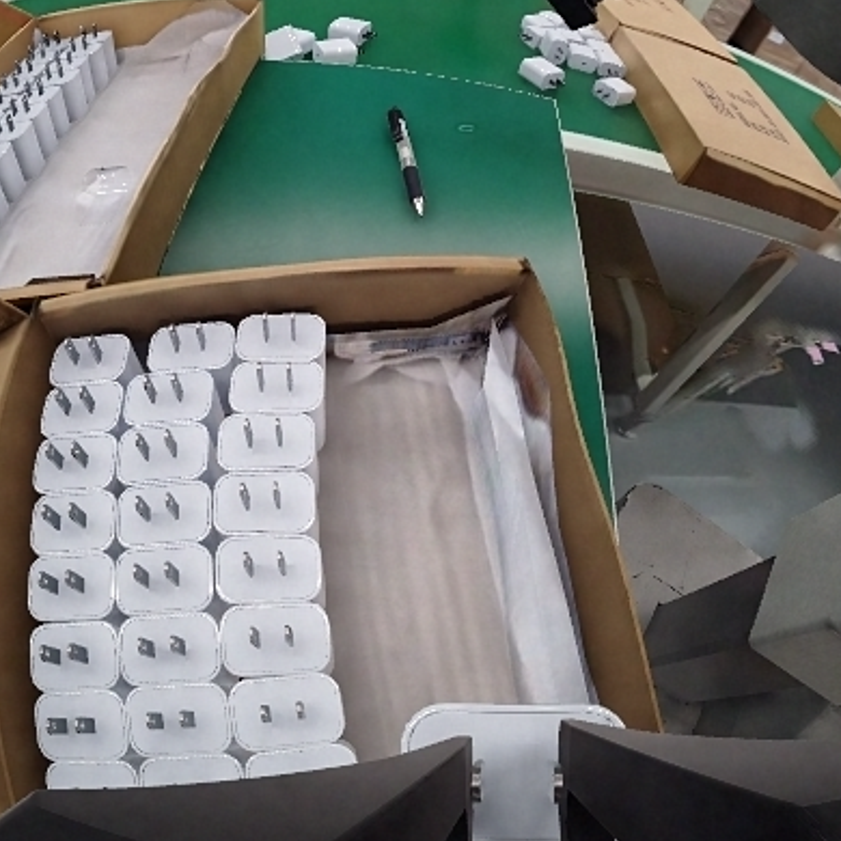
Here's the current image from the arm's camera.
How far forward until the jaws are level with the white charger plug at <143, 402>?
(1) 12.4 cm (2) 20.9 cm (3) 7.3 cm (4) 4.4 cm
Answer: 1
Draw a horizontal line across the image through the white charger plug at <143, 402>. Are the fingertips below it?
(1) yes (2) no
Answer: 1
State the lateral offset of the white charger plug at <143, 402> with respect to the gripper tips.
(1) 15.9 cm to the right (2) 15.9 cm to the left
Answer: 2
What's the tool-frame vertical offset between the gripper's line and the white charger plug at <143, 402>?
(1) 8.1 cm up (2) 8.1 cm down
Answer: 1
